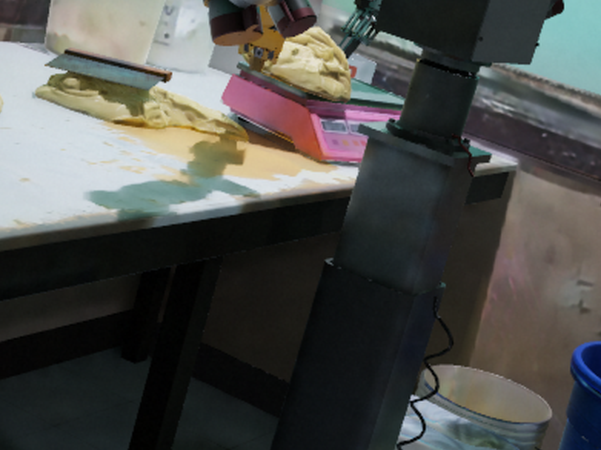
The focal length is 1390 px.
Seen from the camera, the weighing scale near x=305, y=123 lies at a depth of 2.65 m.
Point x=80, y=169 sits 2.07 m from the camera.
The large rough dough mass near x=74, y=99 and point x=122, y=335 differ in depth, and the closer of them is the large rough dough mass near x=74, y=99.
